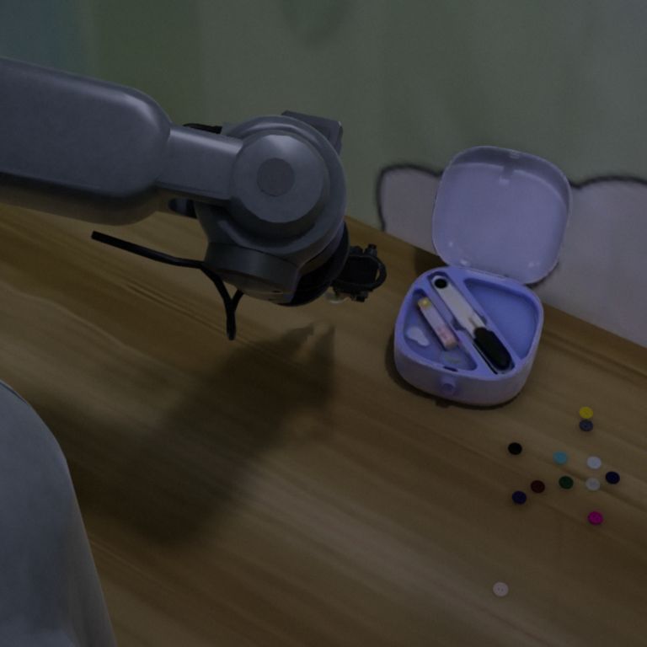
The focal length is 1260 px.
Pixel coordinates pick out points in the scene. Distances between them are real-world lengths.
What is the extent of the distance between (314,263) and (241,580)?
26.9cm

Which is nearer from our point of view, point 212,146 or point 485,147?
point 212,146

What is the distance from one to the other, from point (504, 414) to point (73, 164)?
0.475m

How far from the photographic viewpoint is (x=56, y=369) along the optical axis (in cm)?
108.0

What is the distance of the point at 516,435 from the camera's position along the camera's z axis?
3.387 ft

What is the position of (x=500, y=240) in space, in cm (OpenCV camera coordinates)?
(15.5, -7.2, 109.8)

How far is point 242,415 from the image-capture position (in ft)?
3.436

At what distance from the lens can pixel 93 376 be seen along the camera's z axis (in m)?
1.075

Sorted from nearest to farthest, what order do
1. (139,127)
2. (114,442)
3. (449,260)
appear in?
(139,127) < (114,442) < (449,260)

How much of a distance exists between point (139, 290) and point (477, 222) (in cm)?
30.9

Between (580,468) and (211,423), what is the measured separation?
304 mm

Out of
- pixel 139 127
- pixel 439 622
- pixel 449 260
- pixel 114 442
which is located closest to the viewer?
pixel 139 127

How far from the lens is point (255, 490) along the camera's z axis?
999 millimetres

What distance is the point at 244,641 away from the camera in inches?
36.02

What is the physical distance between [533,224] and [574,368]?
129 millimetres

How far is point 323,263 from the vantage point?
33.03 inches

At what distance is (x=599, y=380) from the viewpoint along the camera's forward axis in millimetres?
1070

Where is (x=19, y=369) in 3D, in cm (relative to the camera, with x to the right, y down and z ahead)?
(-26.1, 3.9, 108.1)

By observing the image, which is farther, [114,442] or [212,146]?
[114,442]

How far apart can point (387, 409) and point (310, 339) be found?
0.100 meters

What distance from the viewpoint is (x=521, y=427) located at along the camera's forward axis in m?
1.038

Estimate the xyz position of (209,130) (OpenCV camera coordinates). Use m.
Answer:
(-0.077, -0.131, 0.849)

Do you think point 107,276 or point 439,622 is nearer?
point 439,622
